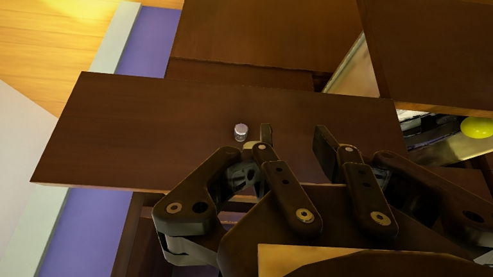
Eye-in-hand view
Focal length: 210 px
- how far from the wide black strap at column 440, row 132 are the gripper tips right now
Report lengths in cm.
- 41.0 cm.
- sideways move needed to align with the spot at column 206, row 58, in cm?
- 14.6 cm to the left.
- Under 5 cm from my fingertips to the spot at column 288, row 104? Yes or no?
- No.
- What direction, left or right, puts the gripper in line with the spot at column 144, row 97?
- Left.
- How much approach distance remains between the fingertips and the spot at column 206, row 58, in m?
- 0.390 m.
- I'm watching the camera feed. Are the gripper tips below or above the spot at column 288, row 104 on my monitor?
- Below.
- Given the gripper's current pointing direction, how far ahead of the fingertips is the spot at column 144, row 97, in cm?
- 5.7 cm.
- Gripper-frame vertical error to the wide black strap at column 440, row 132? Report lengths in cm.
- 9.5 cm down.
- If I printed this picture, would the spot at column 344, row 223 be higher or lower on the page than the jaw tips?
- Lower.
